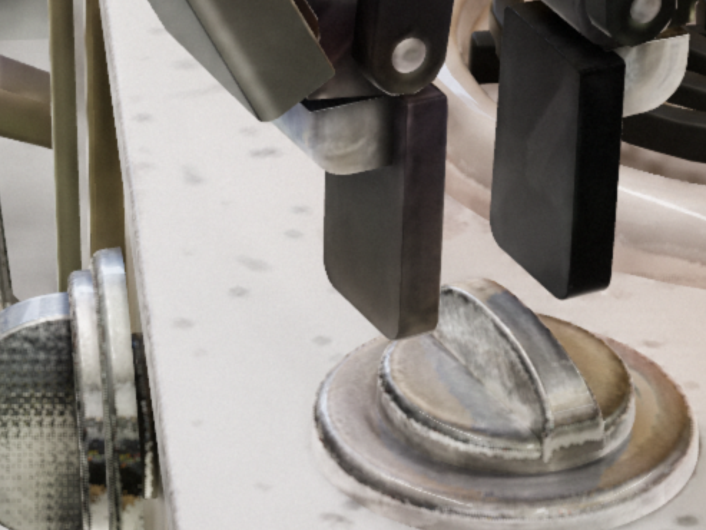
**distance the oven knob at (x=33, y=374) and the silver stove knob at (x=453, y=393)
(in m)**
Best guess: 0.126 m.

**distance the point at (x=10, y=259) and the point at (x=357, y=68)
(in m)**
Best guess: 1.298 m.

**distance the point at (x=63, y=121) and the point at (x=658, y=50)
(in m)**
Best guess: 0.505 m.

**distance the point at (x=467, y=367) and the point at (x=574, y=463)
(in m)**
Best guess: 0.022 m.

